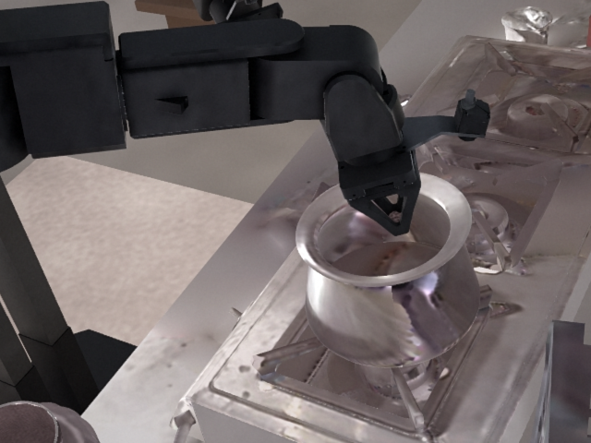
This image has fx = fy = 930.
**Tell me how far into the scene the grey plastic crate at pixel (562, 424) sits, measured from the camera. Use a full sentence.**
Measured from the camera, the grey plastic crate at pixel (562, 424) is 0.932 m away.

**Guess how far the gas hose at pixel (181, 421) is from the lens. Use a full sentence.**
From where the picture was taken, the gas hose at pixel (181, 421) is about 0.949 m away.

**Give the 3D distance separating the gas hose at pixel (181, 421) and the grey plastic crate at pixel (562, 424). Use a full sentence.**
A straight line from the gas hose at pixel (181, 421) to the grey plastic crate at pixel (562, 424) would be 0.386 m long.

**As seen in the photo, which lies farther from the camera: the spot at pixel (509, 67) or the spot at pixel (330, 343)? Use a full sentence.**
Given the spot at pixel (509, 67) and the spot at pixel (330, 343), the farther one from the lens is the spot at pixel (509, 67).

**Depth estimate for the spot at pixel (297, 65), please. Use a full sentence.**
The distance between the lens and the spot at pixel (297, 65) is 0.739 m.

